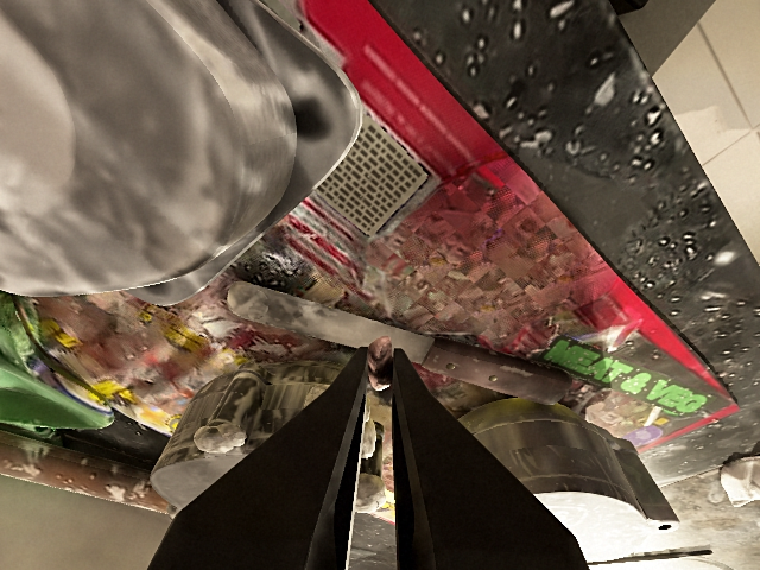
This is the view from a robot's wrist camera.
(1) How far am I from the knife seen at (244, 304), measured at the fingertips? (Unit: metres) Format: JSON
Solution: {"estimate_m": 0.091}
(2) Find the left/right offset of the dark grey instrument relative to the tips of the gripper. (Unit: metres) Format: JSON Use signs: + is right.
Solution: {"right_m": 0.302}
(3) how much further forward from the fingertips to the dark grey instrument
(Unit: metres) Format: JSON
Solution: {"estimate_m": 0.070}
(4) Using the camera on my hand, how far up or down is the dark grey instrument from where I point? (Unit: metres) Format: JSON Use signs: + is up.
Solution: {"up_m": -0.313}
